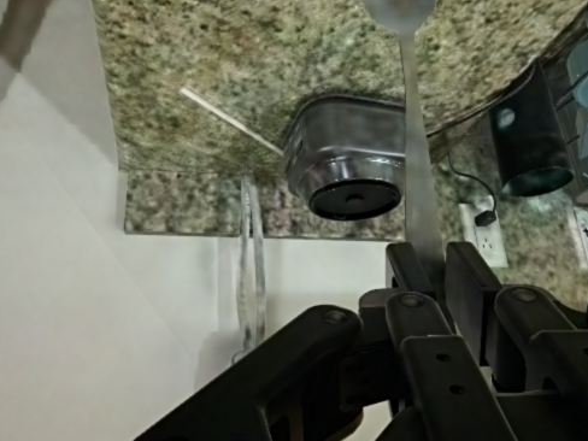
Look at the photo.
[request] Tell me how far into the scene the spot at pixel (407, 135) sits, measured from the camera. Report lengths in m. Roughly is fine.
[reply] 0.18 m
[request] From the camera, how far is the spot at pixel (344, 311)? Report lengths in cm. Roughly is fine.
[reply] 12 cm
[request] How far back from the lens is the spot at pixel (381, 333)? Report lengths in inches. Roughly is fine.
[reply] 5 in
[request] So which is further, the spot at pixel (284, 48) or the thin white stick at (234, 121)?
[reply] the thin white stick at (234, 121)
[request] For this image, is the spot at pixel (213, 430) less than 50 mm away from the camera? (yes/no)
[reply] no
